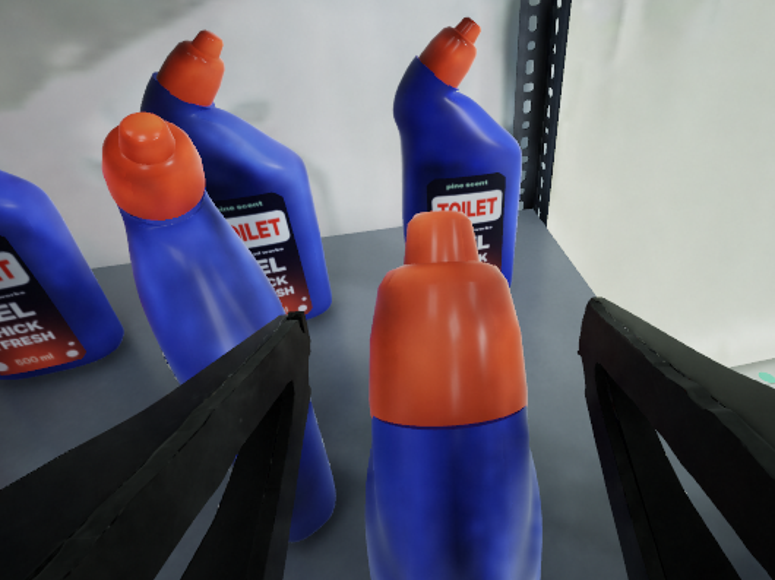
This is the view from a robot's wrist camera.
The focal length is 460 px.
- the spot at pixel (5, 284) L/R of the jaws: left
- the spot at pixel (5, 284) offset from the fingertips along pointing direction (inches): 6.7
- lateral move to align with the spot at pixel (119, 170) (inches): 4.1 to the left
- required lateral move for the spot at pixel (489, 246): right
